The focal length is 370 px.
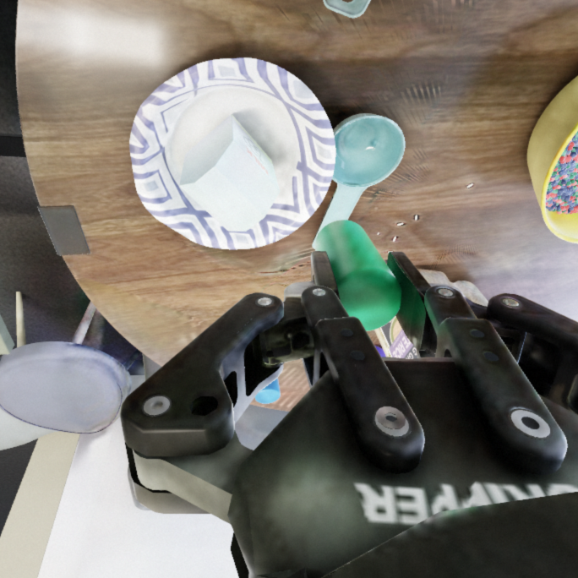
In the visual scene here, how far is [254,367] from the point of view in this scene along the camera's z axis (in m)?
0.126

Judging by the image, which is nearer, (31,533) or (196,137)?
(196,137)

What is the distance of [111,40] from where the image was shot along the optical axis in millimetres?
225

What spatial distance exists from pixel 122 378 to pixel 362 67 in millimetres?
1516

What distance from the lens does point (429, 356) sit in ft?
0.430

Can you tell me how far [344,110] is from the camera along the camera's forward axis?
0.920ft

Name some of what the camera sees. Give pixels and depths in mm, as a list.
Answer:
- yellow bowl (565,115): 266 mm

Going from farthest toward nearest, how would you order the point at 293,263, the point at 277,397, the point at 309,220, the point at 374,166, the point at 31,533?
the point at 31,533 > the point at 277,397 > the point at 293,263 > the point at 309,220 > the point at 374,166

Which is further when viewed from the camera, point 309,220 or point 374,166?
point 309,220

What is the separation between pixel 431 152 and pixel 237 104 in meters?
0.176

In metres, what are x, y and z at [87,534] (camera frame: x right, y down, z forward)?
(-0.783, 0.935, 1.543)

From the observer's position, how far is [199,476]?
76 mm

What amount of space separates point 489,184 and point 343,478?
36.7cm

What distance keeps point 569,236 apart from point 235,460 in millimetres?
377

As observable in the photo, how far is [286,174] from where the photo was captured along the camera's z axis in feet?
1.015

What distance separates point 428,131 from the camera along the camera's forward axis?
0.997 ft

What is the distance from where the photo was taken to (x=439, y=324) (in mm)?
108

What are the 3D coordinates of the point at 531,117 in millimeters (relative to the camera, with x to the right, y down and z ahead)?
(212, -152, 309)
